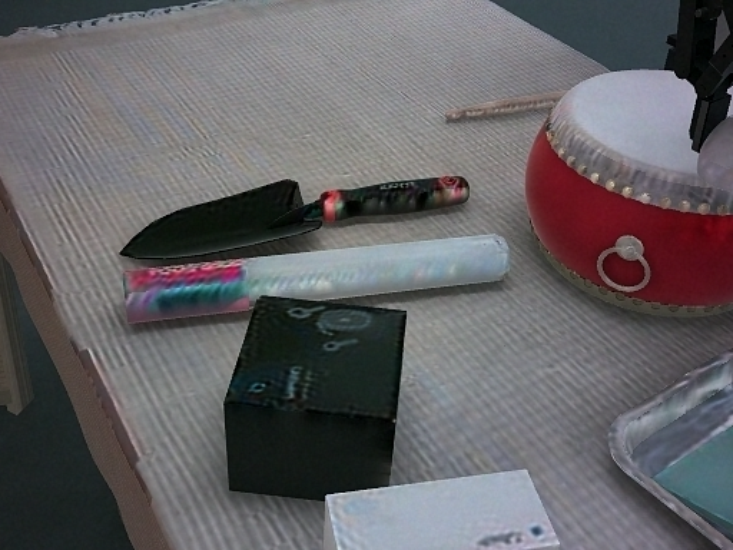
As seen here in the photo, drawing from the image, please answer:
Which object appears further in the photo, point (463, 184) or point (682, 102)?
point (463, 184)

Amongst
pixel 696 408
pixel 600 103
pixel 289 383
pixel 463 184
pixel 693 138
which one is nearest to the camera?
pixel 289 383

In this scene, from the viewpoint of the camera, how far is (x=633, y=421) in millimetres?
668

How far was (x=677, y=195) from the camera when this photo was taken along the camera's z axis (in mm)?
721

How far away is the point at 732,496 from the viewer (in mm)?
639

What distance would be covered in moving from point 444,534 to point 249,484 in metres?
0.149

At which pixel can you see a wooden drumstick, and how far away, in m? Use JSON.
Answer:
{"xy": [513, 108], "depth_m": 1.069}

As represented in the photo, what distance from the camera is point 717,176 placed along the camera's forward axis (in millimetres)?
601

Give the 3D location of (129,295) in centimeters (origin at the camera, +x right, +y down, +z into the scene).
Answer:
(-17.8, 1.6, 73.0)

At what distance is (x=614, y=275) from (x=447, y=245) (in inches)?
5.32

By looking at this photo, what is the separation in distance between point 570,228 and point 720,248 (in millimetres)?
114

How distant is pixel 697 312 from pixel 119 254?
0.481 metres

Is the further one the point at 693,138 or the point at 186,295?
the point at 186,295

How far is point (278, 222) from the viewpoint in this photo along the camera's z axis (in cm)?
86.3

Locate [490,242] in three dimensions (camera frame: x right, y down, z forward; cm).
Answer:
(10.2, -2.7, 80.1)

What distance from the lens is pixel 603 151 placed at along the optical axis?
748 millimetres

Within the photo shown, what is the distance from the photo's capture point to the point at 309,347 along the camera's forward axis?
0.624 m

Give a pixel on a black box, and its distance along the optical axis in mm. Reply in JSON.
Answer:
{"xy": [314, 444], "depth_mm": 591}

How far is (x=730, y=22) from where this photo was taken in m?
0.588

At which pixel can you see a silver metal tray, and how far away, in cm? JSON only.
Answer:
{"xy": [709, 407], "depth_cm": 71.0}
